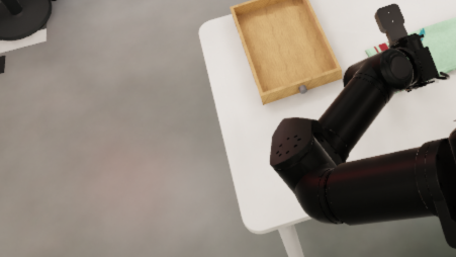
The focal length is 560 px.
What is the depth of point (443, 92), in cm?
129.0
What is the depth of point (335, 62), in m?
1.326
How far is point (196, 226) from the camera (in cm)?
199.6
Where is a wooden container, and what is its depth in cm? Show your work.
Position in the image: (280, 36)
Endpoints: (246, 57), (323, 30)
Apparent size = √((323 - 246)² + (57 - 30)²) = 82 px
Physical size ≈ 20.0 cm
Distance from the camera = focal length × physical size / apparent size = 560 × 20.0 / 82 = 136.6 cm
